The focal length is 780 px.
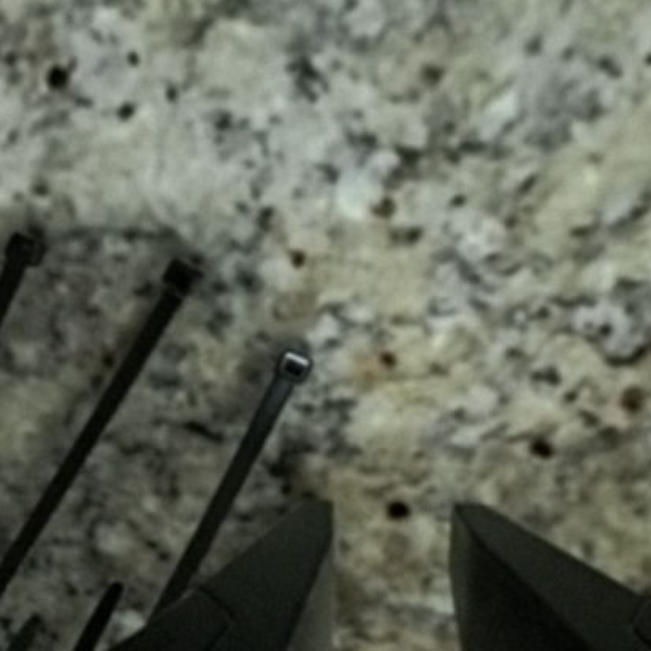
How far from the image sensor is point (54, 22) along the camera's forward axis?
0.518ft

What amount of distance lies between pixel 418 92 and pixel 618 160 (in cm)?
3.9

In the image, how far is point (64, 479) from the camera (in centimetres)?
17.4

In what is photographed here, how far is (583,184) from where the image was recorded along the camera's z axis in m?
0.148

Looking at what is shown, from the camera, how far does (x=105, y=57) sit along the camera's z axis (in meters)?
0.158

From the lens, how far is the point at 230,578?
75 millimetres

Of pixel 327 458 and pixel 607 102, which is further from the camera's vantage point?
pixel 327 458

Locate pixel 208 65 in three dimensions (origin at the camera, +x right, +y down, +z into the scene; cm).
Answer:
(-2.3, -5.1, 15.5)

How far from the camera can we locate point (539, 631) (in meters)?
0.071

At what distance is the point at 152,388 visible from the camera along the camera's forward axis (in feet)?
0.567

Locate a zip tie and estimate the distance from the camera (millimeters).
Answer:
(282, 365), 160 millimeters

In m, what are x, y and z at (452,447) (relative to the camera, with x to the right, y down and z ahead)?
(0.026, 0.026, 0.164)

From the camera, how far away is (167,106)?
158 mm

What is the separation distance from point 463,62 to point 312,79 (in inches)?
1.12
